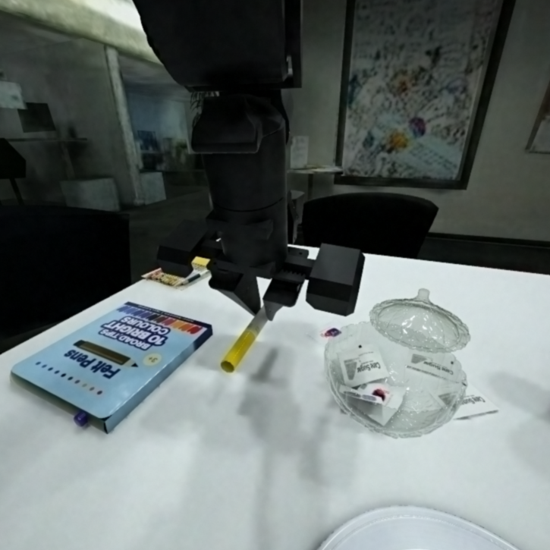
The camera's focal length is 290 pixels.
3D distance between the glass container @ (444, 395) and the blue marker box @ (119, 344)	36.3 cm
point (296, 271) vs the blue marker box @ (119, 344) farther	The blue marker box @ (119, 344)
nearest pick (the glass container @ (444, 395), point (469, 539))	Point (469, 539)
